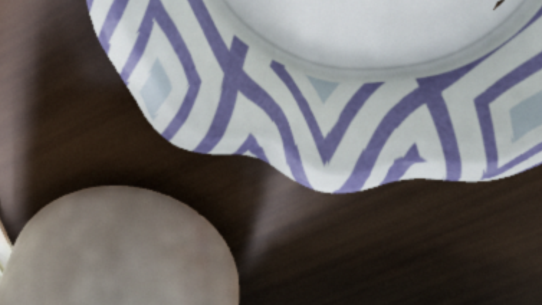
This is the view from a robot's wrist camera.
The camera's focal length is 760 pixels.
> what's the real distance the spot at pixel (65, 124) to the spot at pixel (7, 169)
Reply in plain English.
approx 28 mm
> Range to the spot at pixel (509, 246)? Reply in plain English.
It's roughly 267 mm from the lens.
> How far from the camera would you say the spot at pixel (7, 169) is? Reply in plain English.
Around 245 mm.
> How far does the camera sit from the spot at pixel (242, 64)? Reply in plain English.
That's 214 mm.
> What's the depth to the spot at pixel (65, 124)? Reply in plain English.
It's 236 mm away.
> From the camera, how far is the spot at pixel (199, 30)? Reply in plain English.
Approximately 204 mm.
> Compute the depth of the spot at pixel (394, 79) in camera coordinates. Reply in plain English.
Approximately 227 mm.
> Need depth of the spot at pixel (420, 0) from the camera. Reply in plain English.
It's roughly 216 mm from the lens.
